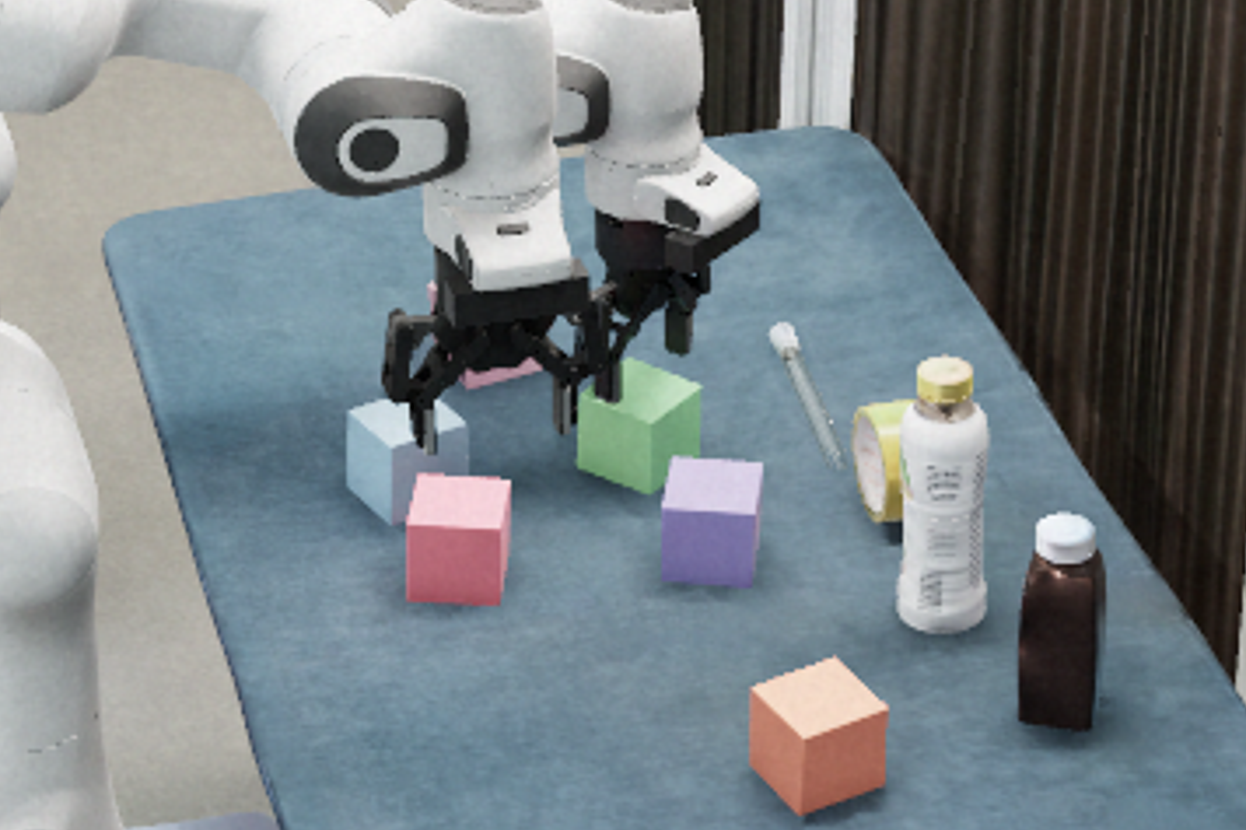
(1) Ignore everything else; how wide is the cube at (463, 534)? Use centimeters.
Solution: roughly 8 cm
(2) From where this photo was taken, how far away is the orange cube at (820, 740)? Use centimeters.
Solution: roughly 307 cm
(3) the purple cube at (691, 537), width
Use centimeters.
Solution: roughly 7 cm
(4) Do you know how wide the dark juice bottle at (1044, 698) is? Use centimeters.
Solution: roughly 6 cm
